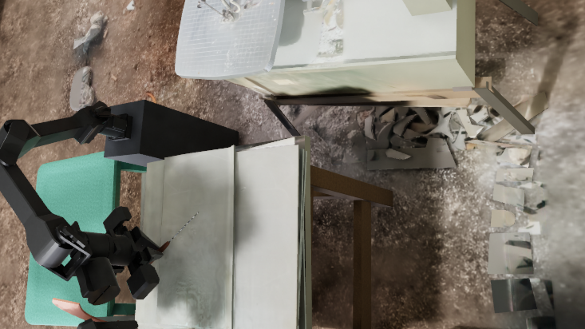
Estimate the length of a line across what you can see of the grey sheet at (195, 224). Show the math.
Actual span ≈ 34.9 cm
Edge pixels: (194, 326), (197, 152)
Span in pixels = √((197 - 194)² + (326 - 152)²) = 174 px
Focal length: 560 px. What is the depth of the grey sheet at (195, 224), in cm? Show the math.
Depth = focal length · actual span / span in pixels = 560 · 34.9 / 174 = 112.3 cm
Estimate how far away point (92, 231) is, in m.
1.562
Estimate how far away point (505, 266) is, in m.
1.207
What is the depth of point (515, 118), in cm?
117.4
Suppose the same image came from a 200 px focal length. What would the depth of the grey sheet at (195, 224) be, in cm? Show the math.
Depth = focal length · actual span / span in pixels = 200 · 34.9 / 174 = 40.1 cm
